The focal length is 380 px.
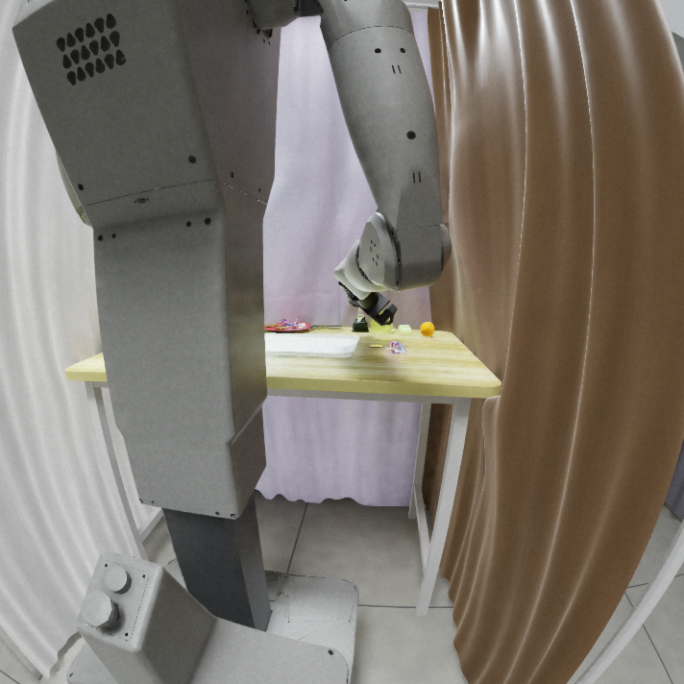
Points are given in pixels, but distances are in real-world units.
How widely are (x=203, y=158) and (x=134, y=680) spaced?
0.566 metres

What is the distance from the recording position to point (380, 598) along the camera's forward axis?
96.2 cm

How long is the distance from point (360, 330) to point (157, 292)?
860mm

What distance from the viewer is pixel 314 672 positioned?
1.349ft

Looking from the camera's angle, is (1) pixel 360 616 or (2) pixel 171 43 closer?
(2) pixel 171 43

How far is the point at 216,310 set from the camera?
392 millimetres

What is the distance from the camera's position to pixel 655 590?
208 millimetres

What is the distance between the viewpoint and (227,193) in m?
0.377

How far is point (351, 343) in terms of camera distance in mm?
1024

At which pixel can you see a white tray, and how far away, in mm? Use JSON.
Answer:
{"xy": [329, 343], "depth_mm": 1020}

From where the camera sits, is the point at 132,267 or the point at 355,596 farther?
the point at 355,596

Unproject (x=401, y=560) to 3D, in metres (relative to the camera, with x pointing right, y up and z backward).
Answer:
(0.208, -0.744, -1.129)

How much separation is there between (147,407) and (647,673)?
1400mm

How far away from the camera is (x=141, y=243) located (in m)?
0.383

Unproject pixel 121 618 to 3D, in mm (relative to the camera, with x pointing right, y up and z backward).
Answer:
(-224, -266, -256)

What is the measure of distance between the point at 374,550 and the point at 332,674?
80.1cm

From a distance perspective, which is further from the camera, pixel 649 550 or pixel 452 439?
pixel 649 550

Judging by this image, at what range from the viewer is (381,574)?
3.486 ft
